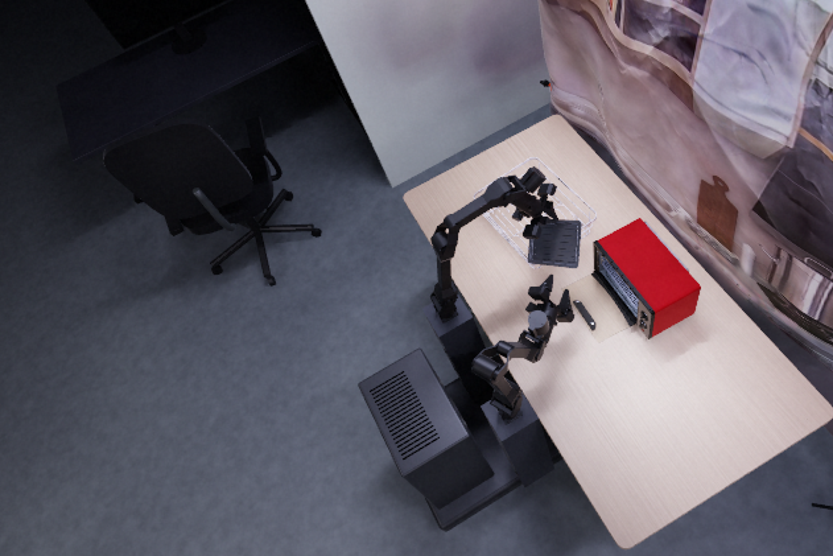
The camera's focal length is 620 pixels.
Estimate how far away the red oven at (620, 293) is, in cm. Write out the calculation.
Real size ≈ 36.8 cm
Edges: (582, 320), (675, 255)
Size in the image = sqrt((675 - 582)^2 + (320 - 255)^2) = 113 px
Distance from the camera = focal length * real size / size in the image = 620 * 36.8 / 113 = 201.9 cm
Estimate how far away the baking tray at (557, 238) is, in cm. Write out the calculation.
Real size ≈ 15.0 cm
Edges: (552, 265), (556, 219)
Size in the image = sqrt((556 - 552)^2 + (265 - 219)^2) = 46 px
Distance from the camera = focal length * real size / size in the image = 620 * 15.0 / 46 = 202.2 cm
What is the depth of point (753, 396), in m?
1.89
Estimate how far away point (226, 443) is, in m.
2.94
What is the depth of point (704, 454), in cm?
182.3
